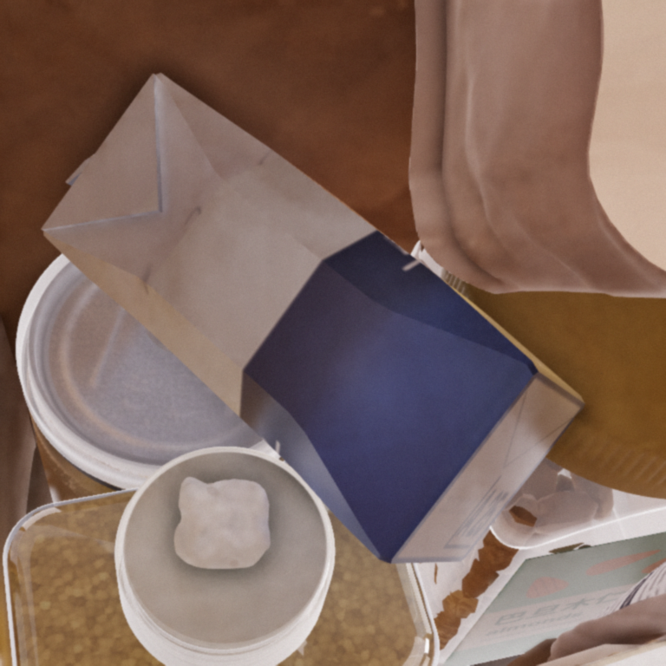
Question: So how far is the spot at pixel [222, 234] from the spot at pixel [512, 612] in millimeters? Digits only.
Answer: 141

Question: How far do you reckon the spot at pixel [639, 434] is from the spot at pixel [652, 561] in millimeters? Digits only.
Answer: 76

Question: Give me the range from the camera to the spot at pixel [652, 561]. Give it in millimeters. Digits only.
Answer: 263

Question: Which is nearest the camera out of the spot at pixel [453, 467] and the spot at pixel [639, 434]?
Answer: spot at pixel [453, 467]

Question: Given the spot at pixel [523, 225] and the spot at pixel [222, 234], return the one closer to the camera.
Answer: spot at pixel [523, 225]

